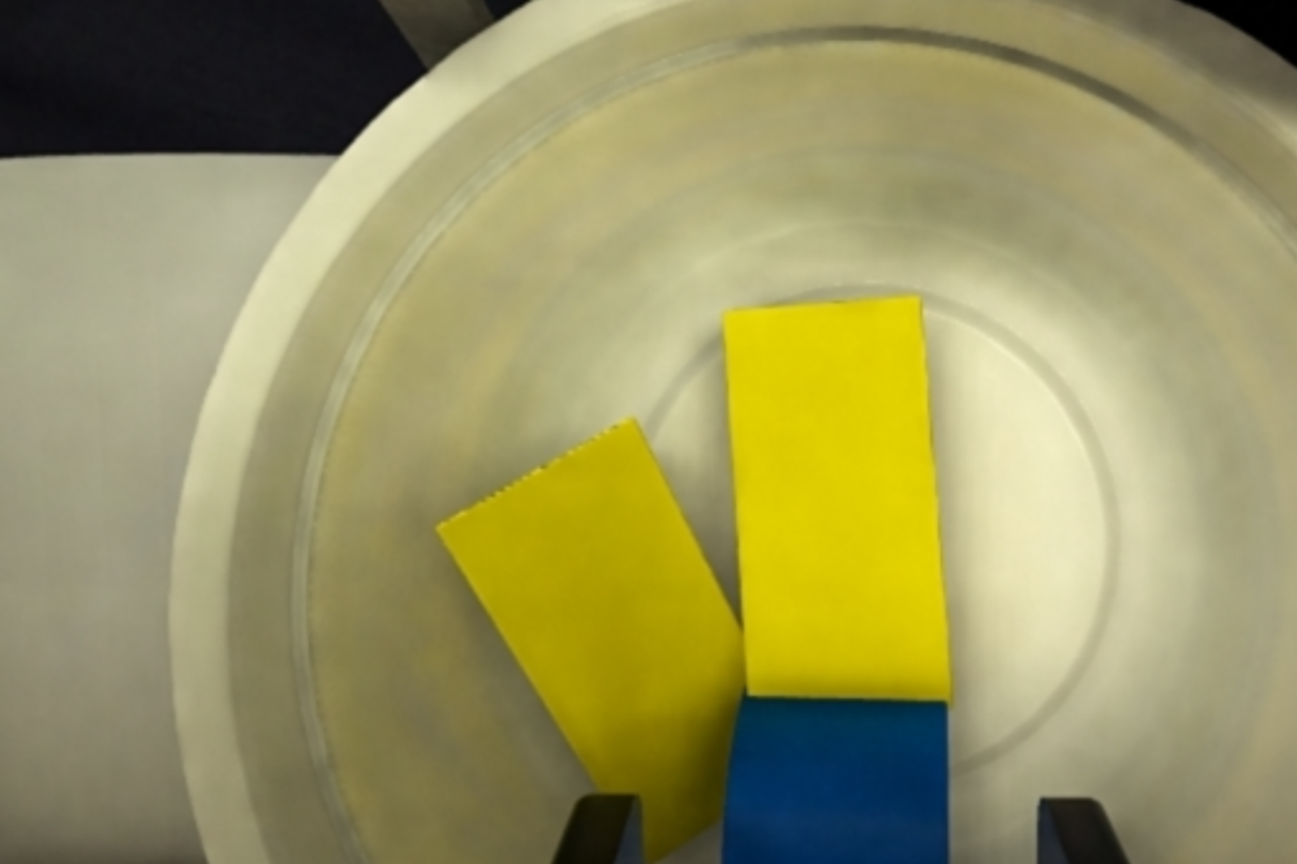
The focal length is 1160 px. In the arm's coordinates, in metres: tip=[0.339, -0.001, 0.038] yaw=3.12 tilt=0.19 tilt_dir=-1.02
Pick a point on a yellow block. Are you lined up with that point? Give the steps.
Yellow block: at (834, 607)
Spot straight below the gripper: (850, 785)
Gap right in the image ≈ -0.002 m
Gap up in the image ≈ 0.021 m
Image right, in the arm's axes = (cos(yaw), sin(yaw)) = (cos(3.12), sin(3.12)) = (-1.000, 0.022)
Image up, in the arm's axes = (-sin(yaw), cos(yaw)) = (-0.022, -1.000)
Move = gap right × image right + gap up × image up = -0.002 × (-1.000, 0.022) + 0.021 × (-0.022, -1.000) = (0.002, -0.021) m
Target = tip + move = (0.339, -0.001) + (0.002, -0.021) = (0.341, -0.022) m
Distance to move = √(0.002² + (-0.021)²) = 0.021 m
Lined up (within 0.02 m)? 0.021 ≥ 0.02, so no
